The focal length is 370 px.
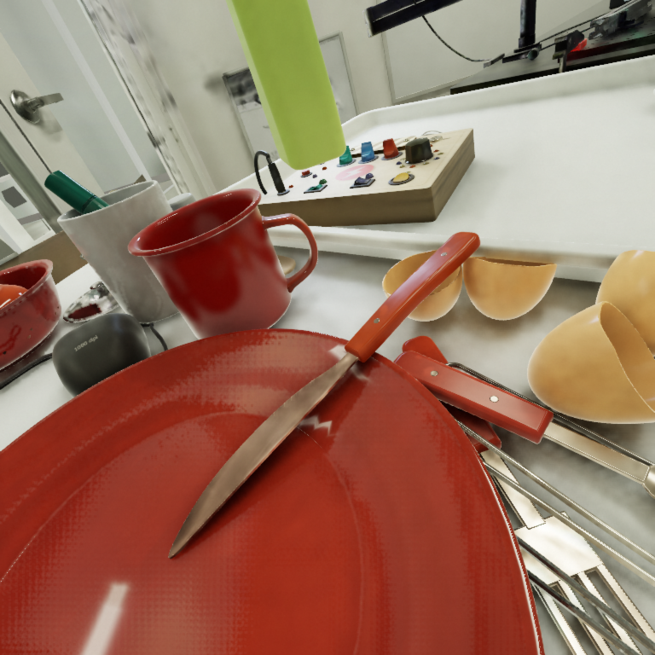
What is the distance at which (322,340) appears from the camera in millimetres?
198

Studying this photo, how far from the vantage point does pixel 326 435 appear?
16.9 centimetres

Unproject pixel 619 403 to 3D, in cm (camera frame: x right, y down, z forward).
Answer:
(9.5, 2.5, 12.0)

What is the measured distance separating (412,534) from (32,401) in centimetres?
29.6

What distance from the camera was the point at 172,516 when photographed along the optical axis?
16.1 cm

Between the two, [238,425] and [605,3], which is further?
[605,3]

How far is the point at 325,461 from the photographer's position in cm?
16.1

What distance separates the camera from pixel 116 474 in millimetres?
189

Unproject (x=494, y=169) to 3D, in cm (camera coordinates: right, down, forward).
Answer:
(16.4, -15.6, 36.4)

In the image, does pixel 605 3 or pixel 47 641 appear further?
pixel 605 3

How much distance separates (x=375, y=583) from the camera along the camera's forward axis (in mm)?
119

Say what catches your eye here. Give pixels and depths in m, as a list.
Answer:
- red-handled spoon [527,422]: 0.135 m
- red-handled knife [395,309]: 0.178 m
- eggshell [587,376]: 0.124 m
- red mug [182,249]: 0.212 m

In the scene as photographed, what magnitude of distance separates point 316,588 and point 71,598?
101 millimetres

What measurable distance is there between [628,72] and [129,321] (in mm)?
608

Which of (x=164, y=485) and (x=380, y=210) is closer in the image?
(x=164, y=485)

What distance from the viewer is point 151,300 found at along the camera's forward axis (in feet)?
1.012

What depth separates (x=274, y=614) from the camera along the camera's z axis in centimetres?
12.2

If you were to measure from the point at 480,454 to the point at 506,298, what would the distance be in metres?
0.079
